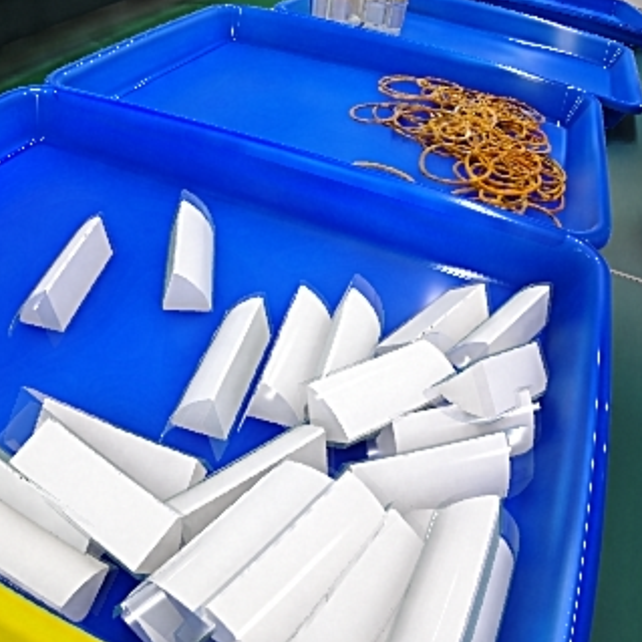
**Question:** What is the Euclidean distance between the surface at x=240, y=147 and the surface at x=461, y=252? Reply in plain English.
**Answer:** Looks like 120 millimetres.

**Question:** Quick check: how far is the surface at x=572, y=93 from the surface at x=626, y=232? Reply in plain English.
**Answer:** Close to 159 millimetres.

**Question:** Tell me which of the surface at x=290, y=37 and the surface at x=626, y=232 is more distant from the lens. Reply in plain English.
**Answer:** Looks like the surface at x=290, y=37.

